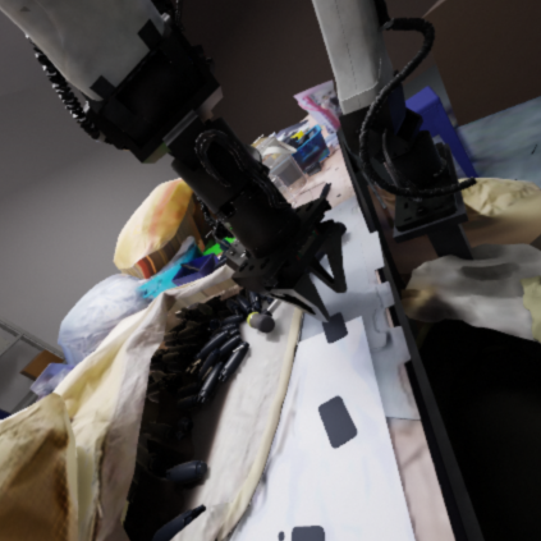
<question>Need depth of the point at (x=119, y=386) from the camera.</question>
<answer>30.9 cm.</answer>
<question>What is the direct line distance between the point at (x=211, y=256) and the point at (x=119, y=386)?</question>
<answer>51.4 cm.</answer>
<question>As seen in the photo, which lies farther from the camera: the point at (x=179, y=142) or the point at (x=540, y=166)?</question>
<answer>The point at (x=540, y=166).</answer>
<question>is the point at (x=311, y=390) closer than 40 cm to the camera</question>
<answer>Yes.</answer>
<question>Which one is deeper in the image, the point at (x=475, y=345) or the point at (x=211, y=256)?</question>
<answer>The point at (x=211, y=256).</answer>
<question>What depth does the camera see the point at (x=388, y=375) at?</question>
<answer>22.3 cm.</answer>
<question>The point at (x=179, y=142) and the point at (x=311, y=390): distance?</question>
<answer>24.2 cm.</answer>
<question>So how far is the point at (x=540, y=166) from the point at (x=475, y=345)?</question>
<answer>120.3 cm.</answer>
